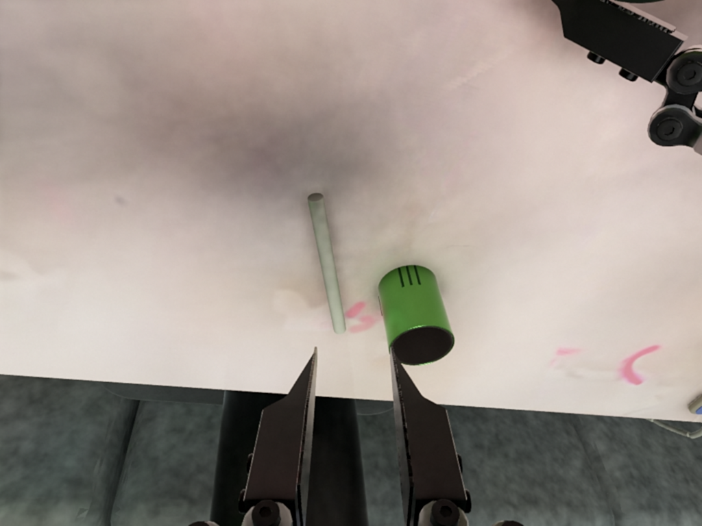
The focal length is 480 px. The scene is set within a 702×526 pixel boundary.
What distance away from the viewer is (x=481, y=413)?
954mm

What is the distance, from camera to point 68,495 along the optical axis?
2.142 ft

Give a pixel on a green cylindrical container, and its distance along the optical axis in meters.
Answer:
(411, 303), 0.253 meters

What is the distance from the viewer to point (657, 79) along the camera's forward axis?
12.6 cm

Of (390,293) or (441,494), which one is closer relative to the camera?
(441,494)

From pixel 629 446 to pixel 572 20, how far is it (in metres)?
1.11

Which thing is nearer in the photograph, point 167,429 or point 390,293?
point 390,293

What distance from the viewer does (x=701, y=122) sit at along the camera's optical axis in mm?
120

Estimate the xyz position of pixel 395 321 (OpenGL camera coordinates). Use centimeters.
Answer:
(2.4, -3.1, -25.2)

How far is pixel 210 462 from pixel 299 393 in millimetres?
694

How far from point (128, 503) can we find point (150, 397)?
5.65 inches

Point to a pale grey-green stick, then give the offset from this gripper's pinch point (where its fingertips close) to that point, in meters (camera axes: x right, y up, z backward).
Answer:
[317,218], offset (-0.018, 0.051, -0.076)

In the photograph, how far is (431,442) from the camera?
115 mm

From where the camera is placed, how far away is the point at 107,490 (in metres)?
0.70

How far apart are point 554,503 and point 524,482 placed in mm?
60

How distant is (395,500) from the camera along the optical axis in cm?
77.7

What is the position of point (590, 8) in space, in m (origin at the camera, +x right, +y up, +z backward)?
(0.062, 0.066, -0.124)

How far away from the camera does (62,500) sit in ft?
2.12

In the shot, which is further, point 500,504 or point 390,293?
point 500,504
